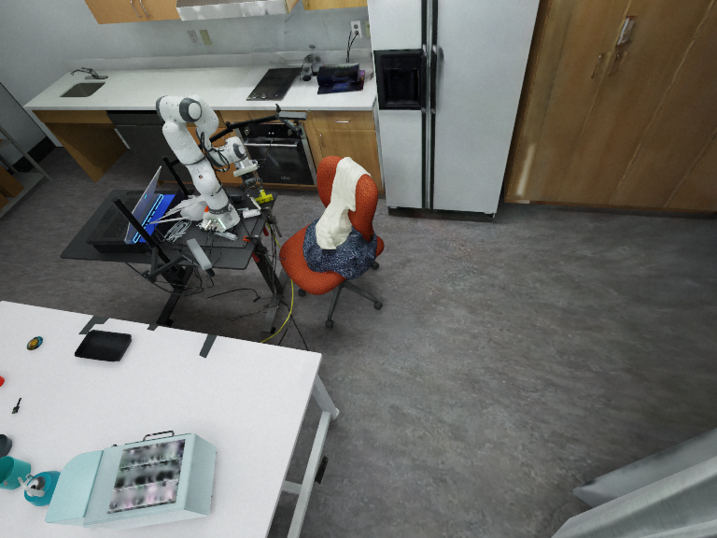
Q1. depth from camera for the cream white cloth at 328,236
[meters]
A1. ~2.19 m

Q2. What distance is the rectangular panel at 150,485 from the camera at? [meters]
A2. ~1.20 m

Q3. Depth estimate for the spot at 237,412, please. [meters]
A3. ~1.52 m

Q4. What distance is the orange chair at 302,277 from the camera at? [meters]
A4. ~2.29 m

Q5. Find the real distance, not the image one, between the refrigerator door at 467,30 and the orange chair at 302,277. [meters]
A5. ~1.59 m

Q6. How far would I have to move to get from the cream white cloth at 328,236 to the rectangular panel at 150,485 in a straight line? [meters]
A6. ~1.39 m

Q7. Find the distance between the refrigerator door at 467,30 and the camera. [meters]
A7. ~1.98 m

